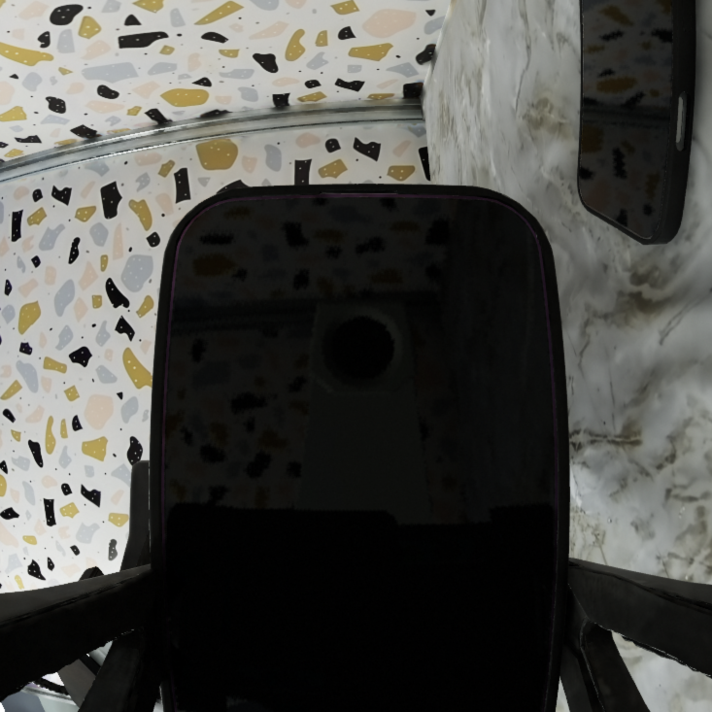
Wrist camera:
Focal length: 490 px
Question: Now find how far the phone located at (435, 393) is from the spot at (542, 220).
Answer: 245 millimetres

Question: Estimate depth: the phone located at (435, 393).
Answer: 83 millimetres

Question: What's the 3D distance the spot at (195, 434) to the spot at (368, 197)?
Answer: 54 millimetres

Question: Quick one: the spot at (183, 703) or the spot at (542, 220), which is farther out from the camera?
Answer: the spot at (542, 220)

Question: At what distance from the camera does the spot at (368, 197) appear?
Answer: 90 millimetres

